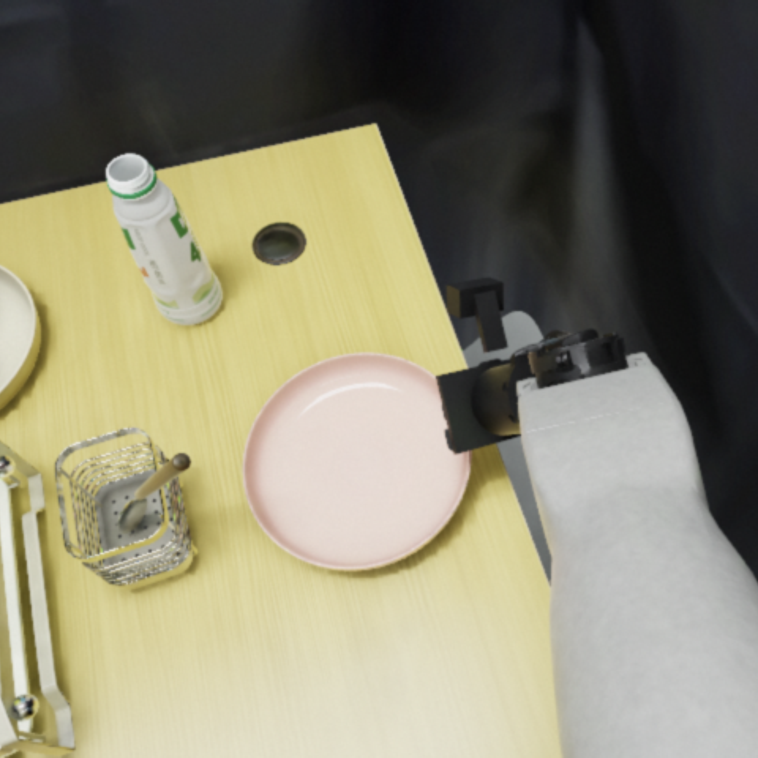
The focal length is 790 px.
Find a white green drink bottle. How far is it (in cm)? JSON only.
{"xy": [141, 209], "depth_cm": 68.6}
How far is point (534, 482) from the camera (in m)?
0.424
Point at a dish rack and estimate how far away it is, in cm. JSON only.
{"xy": [3, 700], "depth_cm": 57.2}
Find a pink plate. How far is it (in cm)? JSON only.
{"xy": [386, 488], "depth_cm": 72.9}
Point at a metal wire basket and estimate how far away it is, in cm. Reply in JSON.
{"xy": [120, 556], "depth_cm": 69.4}
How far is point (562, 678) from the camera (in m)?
0.330
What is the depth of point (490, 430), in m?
0.647
